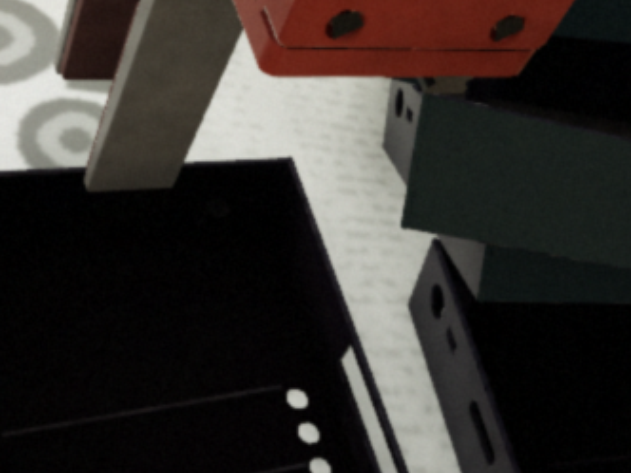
In camera coordinates, the black housing @ 76,340 has a depth of two hundred ninety-four millimetres.
In camera coordinates, point 308,249 has a depth of three hundred ten millimetres.
In camera coordinates, point 18,274 has a depth of two hundred ninety-nine millimetres.
In camera coordinates, point 223,314 has a depth of three hundred ten millimetres.
